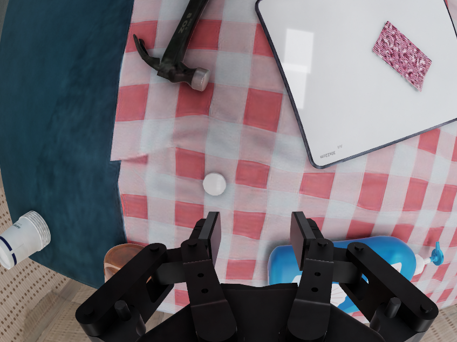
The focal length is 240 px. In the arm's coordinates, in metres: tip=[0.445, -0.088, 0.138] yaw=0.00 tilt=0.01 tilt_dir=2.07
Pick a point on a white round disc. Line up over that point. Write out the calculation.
White round disc: pixel (212, 185)
Going straight down, the gripper lands at: (254, 169)
Gap right in the picture ≈ -0.052 m
Gap up in the picture ≈ -0.018 m
Picture right, in the arm's axes = (cos(yaw), sin(yaw)) = (cos(0.00), sin(0.00)) = (1.000, 0.000)
Picture up, in the arm's axes = (-sin(yaw), cos(yaw)) = (0.000, 1.000)
Move = gap right × picture right + gap up × picture up = -0.052 × (1.000, 0.000) + (-0.018) × (0.000, 1.000) = (-0.052, -0.018) m
New position = tip + move = (0.445, -0.088) + (-0.052, -0.018) = (0.393, -0.106) m
Distance to move = √((-0.052)² + (-0.018)²) = 0.055 m
Lined up before the move (within 0.02 m)? 0.055 ≥ 0.02, so no
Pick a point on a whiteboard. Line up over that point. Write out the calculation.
Whiteboard: pixel (332, 93)
Going straight down, the gripper lands at: (254, 169)
Gap right in the picture ≈ 0.094 m
Gap up in the picture ≈ 0.096 m
Picture right, in the arm's axes = (cos(yaw), sin(yaw)) = (cos(0.00), sin(0.00)) = (1.000, 0.000)
Picture up, in the arm's axes = (-sin(yaw), cos(yaw)) = (0.000, 1.000)
Move = gap right × picture right + gap up × picture up = 0.094 × (1.000, 0.000) + 0.096 × (0.000, 1.000) = (0.094, 0.096) m
New position = tip + move = (0.445, -0.088) + (0.094, 0.096) = (0.539, 0.008) m
Distance to move = √(0.094² + 0.096²) = 0.134 m
Lined up before the move (within 0.02 m)? 0.134 ≥ 0.02, so no
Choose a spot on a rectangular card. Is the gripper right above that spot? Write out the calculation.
Rectangular card: pixel (398, 50)
Going straight down, the gripper lands at: (254, 169)
Gap right in the picture ≈ 0.191 m
Gap up in the picture ≈ 0.164 m
Picture right, in the arm's axes = (cos(yaw), sin(yaw)) = (cos(0.00), sin(0.00)) = (1.000, 0.000)
Picture up, in the arm's axes = (-sin(yaw), cos(yaw)) = (0.000, 1.000)
Move = gap right × picture right + gap up × picture up = 0.191 × (1.000, 0.000) + 0.164 × (0.000, 1.000) = (0.191, 0.164) m
New position = tip + move = (0.445, -0.088) + (0.191, 0.164) = (0.636, 0.076) m
Distance to move = √(0.191² + 0.164²) = 0.252 m
Lined up (within 0.02 m)? 0.252 ≥ 0.02, so no
